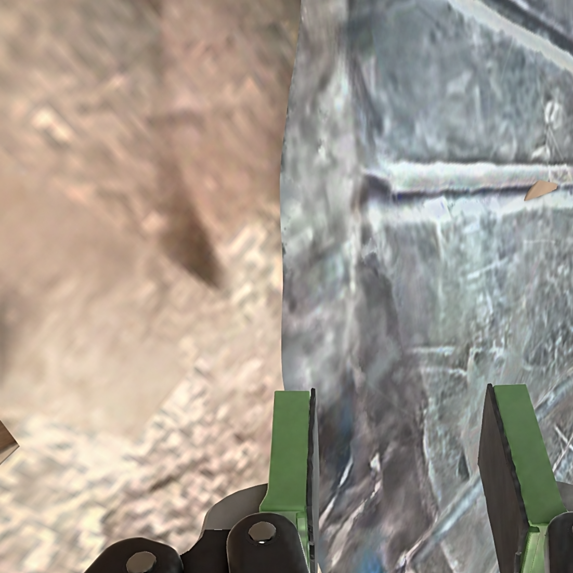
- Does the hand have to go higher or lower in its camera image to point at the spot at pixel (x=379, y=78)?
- up
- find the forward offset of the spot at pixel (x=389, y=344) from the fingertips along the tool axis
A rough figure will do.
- approx. 6 cm
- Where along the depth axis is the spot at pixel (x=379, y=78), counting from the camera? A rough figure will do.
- approx. 18 cm
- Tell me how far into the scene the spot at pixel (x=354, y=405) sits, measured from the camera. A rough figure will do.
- approx. 20 cm
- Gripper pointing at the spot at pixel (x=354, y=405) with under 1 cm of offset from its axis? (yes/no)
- no
